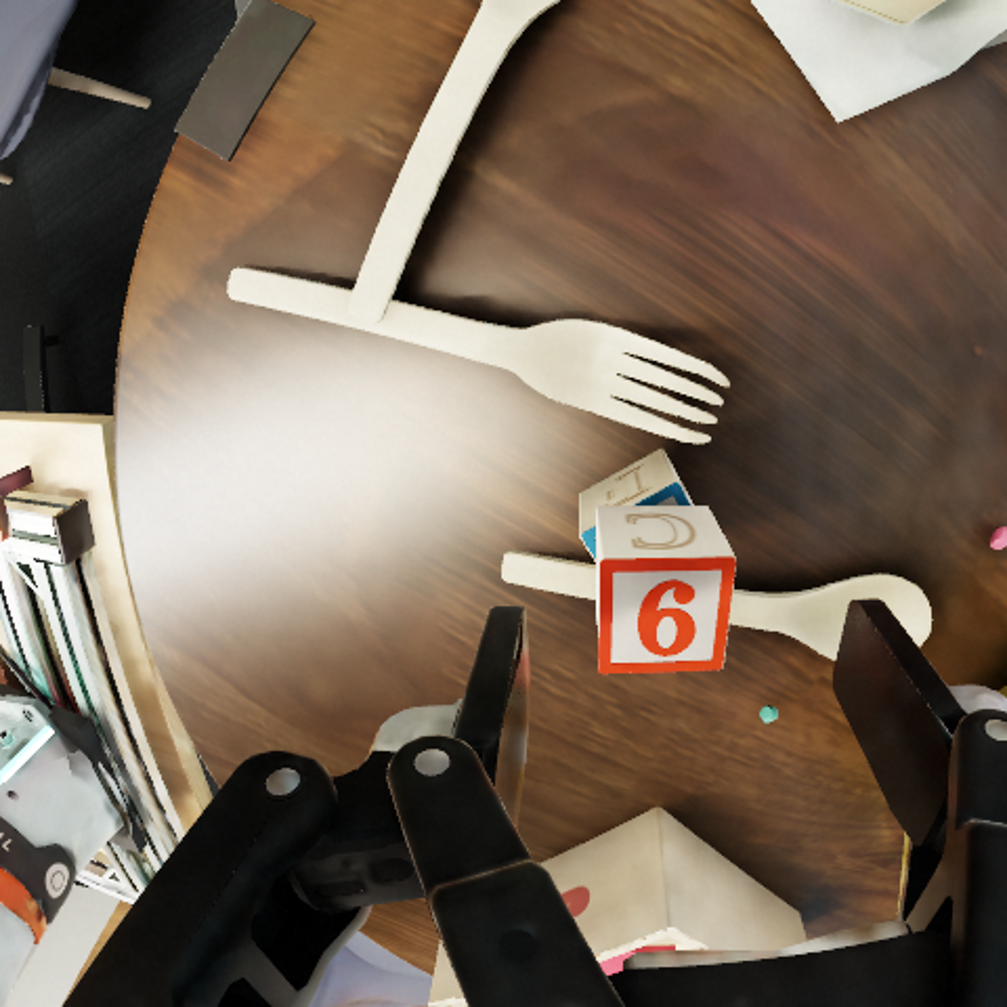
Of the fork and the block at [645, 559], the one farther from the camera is the fork.
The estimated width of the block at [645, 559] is 3.0 cm.
